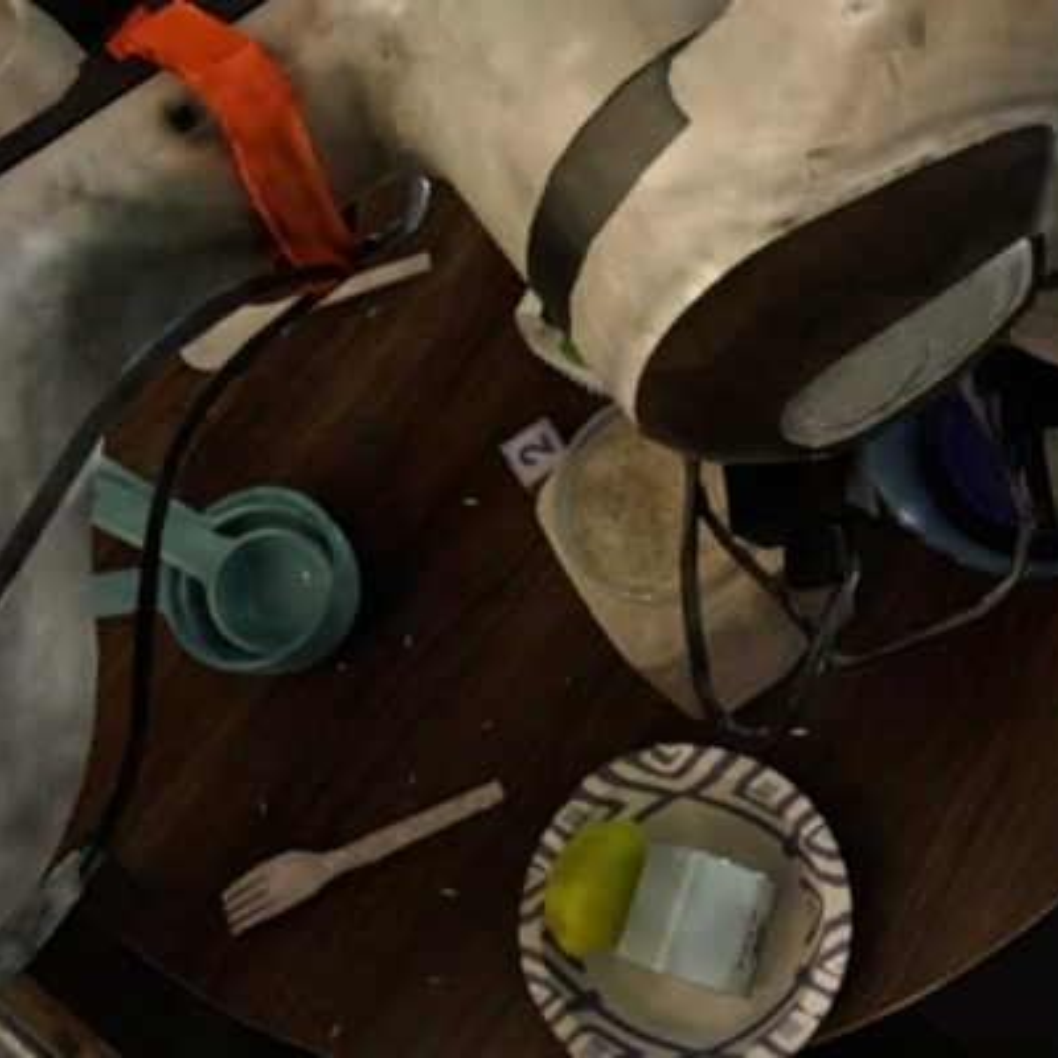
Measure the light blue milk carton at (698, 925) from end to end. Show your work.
Actual span ≈ 5.1 cm
Edge pixels: (680, 981), (719, 860)
Apparent span = √((719 - 680)² + (981 - 860)²) = 127 px
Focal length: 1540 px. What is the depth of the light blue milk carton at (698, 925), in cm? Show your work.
Distance from the camera = focal length × actual span / apparent span = 1540 × 5.1 / 127 = 61.8 cm
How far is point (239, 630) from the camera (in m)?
0.77
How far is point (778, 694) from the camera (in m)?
0.73
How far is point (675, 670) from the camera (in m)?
0.64
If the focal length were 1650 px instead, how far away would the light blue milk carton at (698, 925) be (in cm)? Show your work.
Distance from the camera = focal length × actual span / apparent span = 1650 × 5.1 / 127 = 66.3 cm
